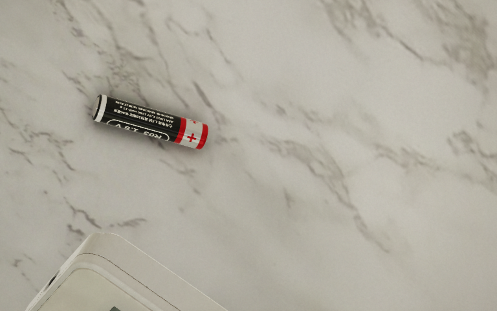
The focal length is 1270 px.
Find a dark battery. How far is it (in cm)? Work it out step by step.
Location: (141, 116)
Endpoints: (93, 106), (207, 138)
Size in pixels = sqrt((207 - 93)^2 + (138 - 106)^2) = 118 px
True size: about 4.5 cm
Depth = focal length * true size / size in pixels = 1270 * 4.5 / 118 = 48.4 cm
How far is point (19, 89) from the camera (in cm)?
47.0
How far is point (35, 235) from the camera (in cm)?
45.5
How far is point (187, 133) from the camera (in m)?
0.479
